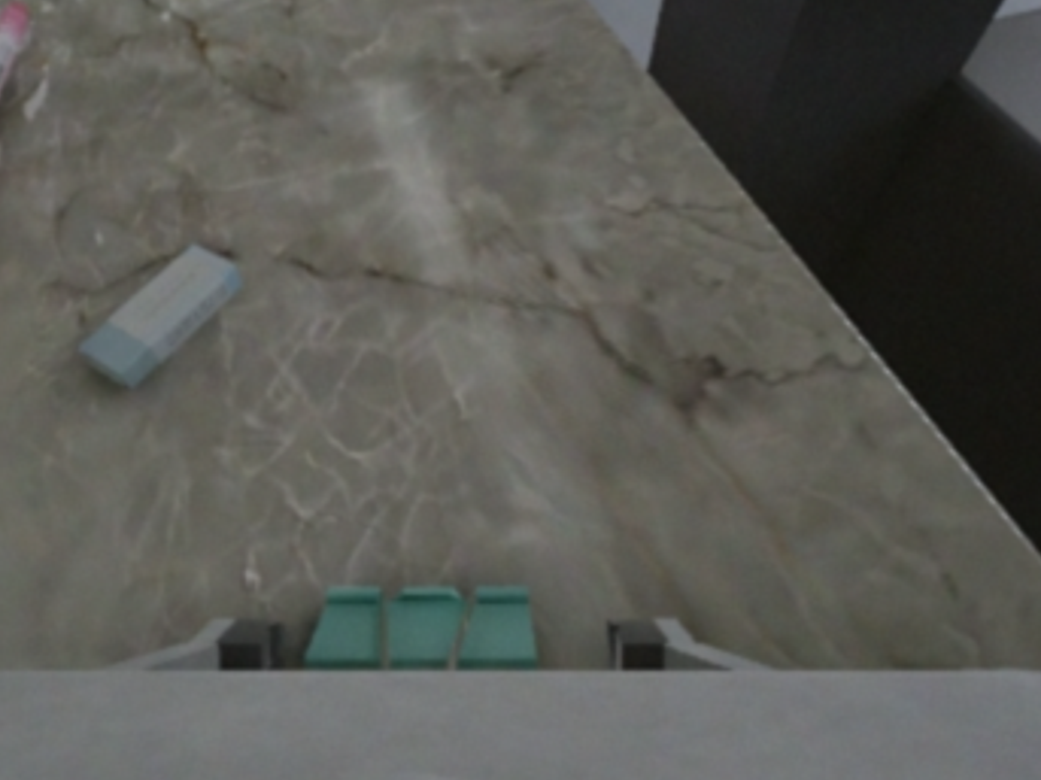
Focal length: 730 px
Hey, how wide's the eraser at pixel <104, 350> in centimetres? 2.2 centimetres, roughly.
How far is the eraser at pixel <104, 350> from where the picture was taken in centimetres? 21.8 centimetres or so.
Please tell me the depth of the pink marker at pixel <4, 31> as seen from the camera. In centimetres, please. 31.0 centimetres or so.
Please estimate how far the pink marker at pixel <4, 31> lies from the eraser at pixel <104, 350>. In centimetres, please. Around 18.8 centimetres.
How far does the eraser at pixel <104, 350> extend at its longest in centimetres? Best guess, 5.1 centimetres.
